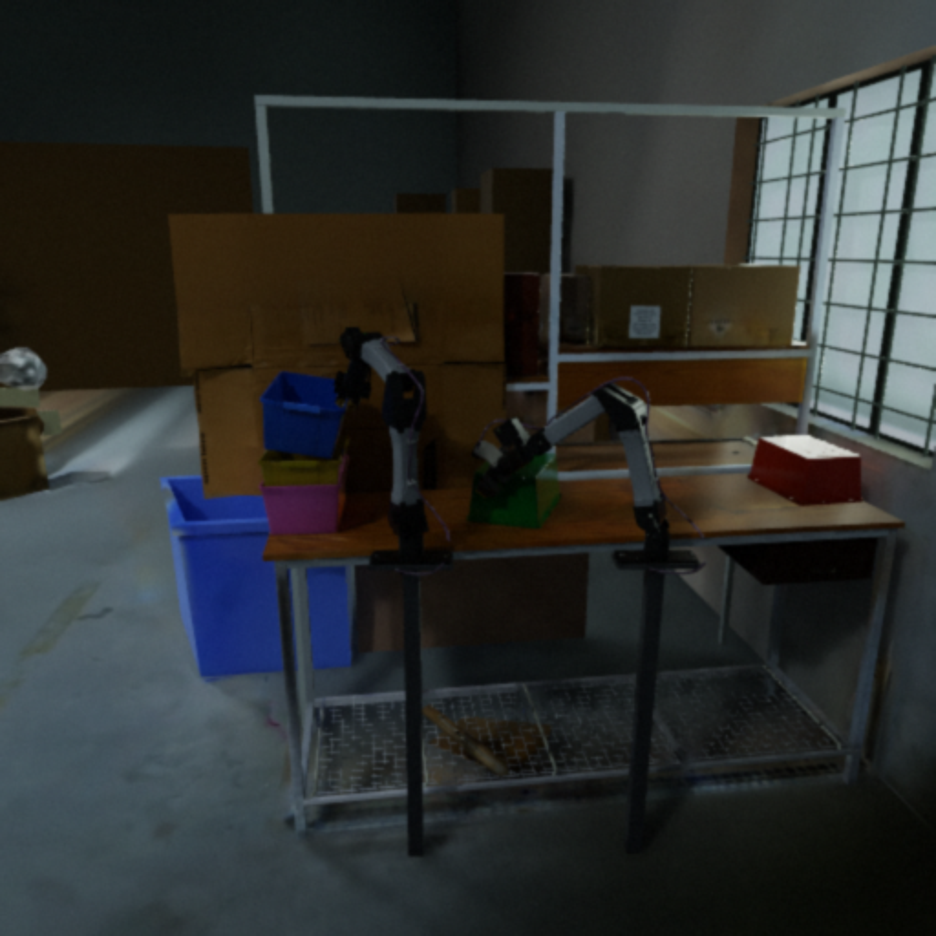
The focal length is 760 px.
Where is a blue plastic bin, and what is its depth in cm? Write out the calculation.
Position in the image: (315, 421)
Opposite edges: (263, 408), (343, 420)
Size in pixels = √((343 - 263)² + (420 - 408)²) = 81 px
Physical size ≈ 20.9 cm
Distance from the camera = focal length · physical size / size in pixels = 760 · 20.9 / 81 = 196.1 cm
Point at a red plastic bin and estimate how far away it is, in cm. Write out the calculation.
Position in the image: (790, 476)
Opposite edges: (751, 470), (861, 470)
Size in pixels = 861 - 751 = 110 px
Physical size ≈ 33.8 cm
Distance from the camera = focal length · physical size / size in pixels = 760 · 33.8 / 110 = 233.5 cm
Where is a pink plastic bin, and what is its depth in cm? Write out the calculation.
Position in the image: (320, 507)
Opposite edges: (266, 512), (345, 493)
Size in pixels = √((345 - 266)² + (512 - 493)²) = 81 px
Physical size ≈ 22.4 cm
Distance from the camera = focal length · physical size / size in pixels = 760 · 22.4 / 81 = 210.2 cm
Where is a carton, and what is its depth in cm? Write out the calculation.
Position in the image: (746, 291)
Opposite edges: (689, 305), (796, 305)
Size in pixels = 796 - 689 = 107 px
Physical size ≈ 36.7 cm
Distance from the camera = focal length · physical size / size in pixels = 760 · 36.7 / 107 = 260.7 cm
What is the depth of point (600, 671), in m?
3.116
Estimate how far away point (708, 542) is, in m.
2.144
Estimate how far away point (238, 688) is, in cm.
300.7
